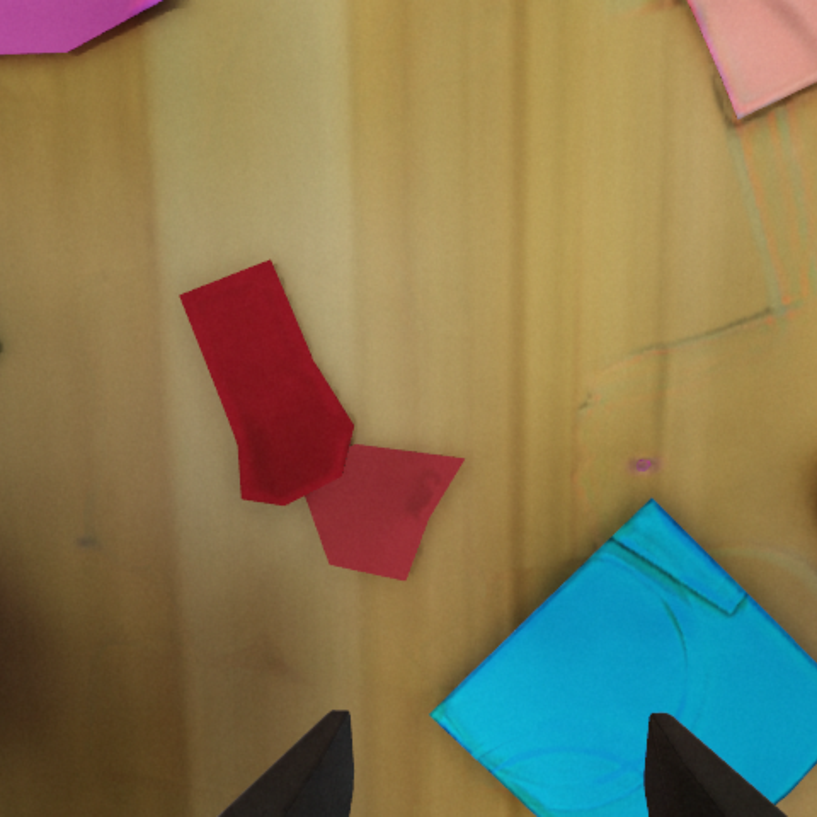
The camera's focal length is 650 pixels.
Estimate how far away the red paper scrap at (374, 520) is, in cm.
18.7
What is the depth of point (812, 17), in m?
0.17
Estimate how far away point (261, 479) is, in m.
0.18
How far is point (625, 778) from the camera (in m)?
0.20
